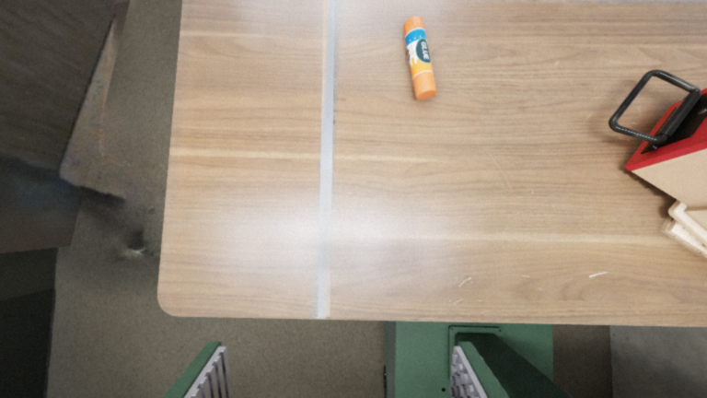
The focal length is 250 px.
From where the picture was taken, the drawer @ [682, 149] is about 10.7 inches away.
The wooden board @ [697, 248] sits 12.8 inches from the camera.
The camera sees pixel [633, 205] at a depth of 13.5 inches.
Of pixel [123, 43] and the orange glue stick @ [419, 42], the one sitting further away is pixel [123, 43].
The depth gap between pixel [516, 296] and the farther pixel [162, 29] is 37.0 inches.
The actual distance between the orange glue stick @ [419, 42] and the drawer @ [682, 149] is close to 12.4 inches.
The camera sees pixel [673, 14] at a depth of 14.3 inches.
